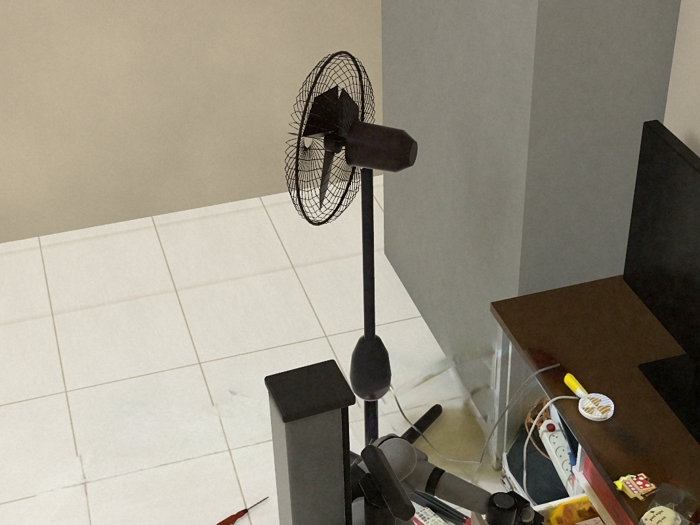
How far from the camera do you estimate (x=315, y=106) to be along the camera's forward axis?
2.75m

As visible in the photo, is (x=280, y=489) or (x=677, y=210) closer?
(x=280, y=489)

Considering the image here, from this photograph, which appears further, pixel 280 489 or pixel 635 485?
pixel 635 485

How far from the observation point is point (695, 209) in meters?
2.70

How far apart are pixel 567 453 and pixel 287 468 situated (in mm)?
1317

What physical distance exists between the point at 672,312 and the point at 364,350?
81.6 cm

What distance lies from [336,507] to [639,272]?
1257 millimetres

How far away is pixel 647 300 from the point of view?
300.9cm

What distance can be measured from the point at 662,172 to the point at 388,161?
0.65 metres

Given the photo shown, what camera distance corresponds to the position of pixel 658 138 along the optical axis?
2796 mm

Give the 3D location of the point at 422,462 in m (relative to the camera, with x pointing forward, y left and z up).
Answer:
(2.669, -0.162, -0.449)

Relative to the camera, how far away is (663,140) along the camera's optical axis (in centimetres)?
278.0

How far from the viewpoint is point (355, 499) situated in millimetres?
2359

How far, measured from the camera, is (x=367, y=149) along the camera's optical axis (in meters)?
2.81

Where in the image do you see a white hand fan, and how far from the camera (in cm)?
(590, 401), 282.2 cm

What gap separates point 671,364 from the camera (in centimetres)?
294.5

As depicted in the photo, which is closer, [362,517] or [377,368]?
[362,517]

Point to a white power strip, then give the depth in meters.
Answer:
(549, 440), 3.181 meters

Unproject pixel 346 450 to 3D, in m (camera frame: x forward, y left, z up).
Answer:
(2.050, 0.006, -0.324)
